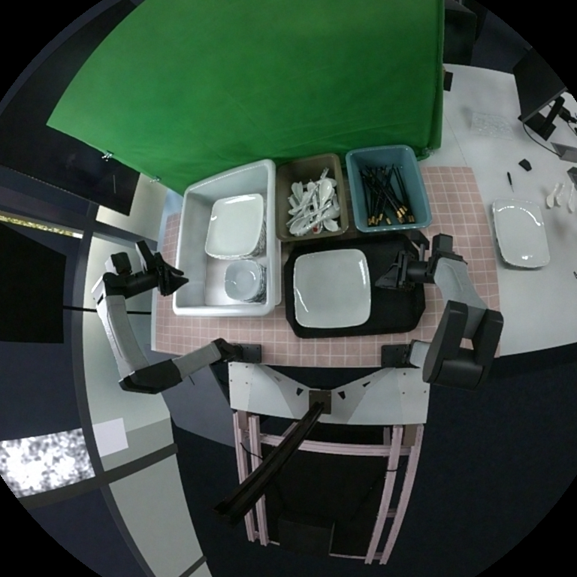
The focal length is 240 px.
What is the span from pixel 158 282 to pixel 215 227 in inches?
15.16

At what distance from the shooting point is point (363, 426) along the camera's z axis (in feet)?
3.568

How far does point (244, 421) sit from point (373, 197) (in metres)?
0.941

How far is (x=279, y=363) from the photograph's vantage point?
2.532ft

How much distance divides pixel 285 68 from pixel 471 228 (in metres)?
0.707

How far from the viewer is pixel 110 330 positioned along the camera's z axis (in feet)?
1.351

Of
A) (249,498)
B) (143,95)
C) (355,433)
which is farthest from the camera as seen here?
(355,433)

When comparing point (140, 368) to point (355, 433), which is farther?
point (355, 433)

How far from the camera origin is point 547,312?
44.9 cm

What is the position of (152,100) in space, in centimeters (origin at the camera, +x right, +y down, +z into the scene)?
(-34.2, -47.5, 39.3)

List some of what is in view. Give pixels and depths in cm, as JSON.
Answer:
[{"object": "white plate", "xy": [321, 276], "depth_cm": 74.6}, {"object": "blue bin", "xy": [416, 199], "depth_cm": 62.8}, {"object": "dish", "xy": [244, 275], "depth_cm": 75.0}]

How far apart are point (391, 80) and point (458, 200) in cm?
45.6

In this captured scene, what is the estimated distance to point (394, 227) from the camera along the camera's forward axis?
0.605m

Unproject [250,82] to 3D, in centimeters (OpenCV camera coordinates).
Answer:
(-8.9, -48.3, 40.1)

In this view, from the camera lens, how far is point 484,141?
576 millimetres

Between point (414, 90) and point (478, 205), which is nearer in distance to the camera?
point (414, 90)

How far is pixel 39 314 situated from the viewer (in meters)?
0.534

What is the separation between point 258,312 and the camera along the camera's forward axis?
65.8 cm
